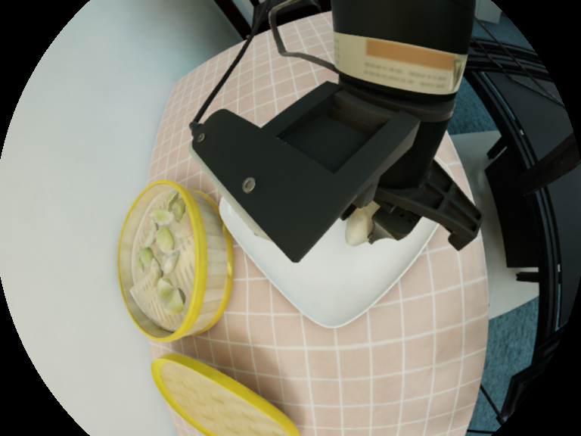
The green dumpling at (169,241) has a depth from the camera of 0.273 m.
The yellow rimmed bamboo steamer basket at (213,292) has a depth from the camera of 0.234 m.
The pale dumpling at (154,276) has a depth from the camera of 0.266 m.
The spot at pixel (282,272) has a depth from the camera of 0.236 m.
